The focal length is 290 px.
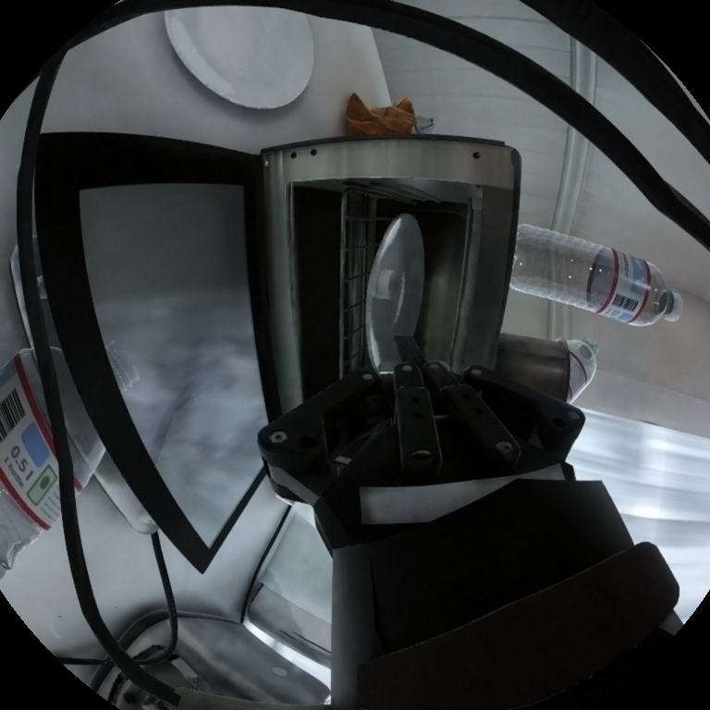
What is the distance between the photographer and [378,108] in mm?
318

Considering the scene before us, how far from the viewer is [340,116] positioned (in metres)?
0.280

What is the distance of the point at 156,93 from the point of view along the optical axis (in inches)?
4.05

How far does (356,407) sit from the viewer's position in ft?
0.438

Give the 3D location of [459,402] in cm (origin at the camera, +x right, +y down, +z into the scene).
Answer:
(3.6, 1.6, 9.6)

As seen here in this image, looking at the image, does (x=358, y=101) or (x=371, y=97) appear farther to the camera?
(x=371, y=97)

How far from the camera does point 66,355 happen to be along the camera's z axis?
0.250 ft

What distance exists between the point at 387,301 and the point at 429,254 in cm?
13.7

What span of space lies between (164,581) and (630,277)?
1.454ft

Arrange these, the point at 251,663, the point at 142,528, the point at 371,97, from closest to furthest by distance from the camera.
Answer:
the point at 142,528 < the point at 251,663 < the point at 371,97

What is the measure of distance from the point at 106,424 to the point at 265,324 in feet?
0.521

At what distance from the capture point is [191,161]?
12.1cm

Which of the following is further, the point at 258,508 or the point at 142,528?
the point at 258,508

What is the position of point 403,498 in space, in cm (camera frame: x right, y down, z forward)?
(1.2, 3.5, 6.6)

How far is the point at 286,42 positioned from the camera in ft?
0.524

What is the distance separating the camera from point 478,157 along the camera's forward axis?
140mm

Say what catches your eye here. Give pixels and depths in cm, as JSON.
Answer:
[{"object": "water bottle", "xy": [635, 298], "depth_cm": 16.4}, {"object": "black power cord", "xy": [174, 628], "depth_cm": 12.3}, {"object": "oven rack", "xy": [348, 249], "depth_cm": 20.9}]

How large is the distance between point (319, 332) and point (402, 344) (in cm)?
17.0
